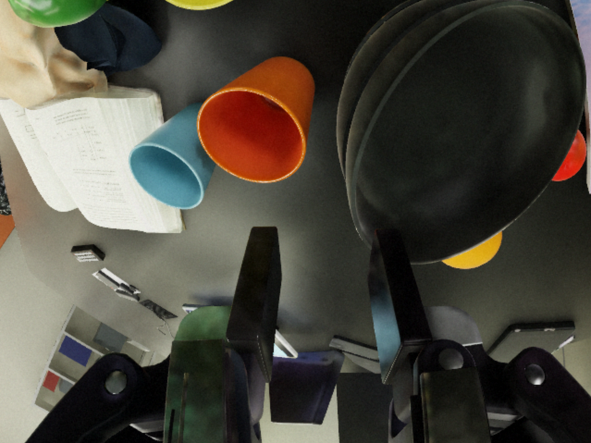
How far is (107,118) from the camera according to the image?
0.280 m

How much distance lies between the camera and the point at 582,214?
251mm

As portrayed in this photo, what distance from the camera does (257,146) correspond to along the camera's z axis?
9.62 inches

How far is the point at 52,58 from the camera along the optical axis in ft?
0.679

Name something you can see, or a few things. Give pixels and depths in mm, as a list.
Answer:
- black bowl (368, 62): 120 mm
- orange cup (252, 119): 252 mm
- blue cup (153, 160): 281 mm

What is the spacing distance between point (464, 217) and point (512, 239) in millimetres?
172

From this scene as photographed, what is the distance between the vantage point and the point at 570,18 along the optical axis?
0.125 meters

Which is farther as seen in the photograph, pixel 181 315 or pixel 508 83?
pixel 181 315

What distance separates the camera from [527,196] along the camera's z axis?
18.5cm

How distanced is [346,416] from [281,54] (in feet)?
4.257

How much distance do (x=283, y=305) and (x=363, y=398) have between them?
78.0 centimetres

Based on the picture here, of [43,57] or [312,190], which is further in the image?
[312,190]

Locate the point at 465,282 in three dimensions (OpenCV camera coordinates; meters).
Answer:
(0.250, 0.092, 0.407)

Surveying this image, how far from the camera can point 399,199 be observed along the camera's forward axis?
208 millimetres

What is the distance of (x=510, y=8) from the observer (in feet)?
0.325

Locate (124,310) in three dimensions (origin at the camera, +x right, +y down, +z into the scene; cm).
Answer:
(-75.0, 38.6, 118.6)

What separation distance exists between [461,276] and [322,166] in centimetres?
26.4
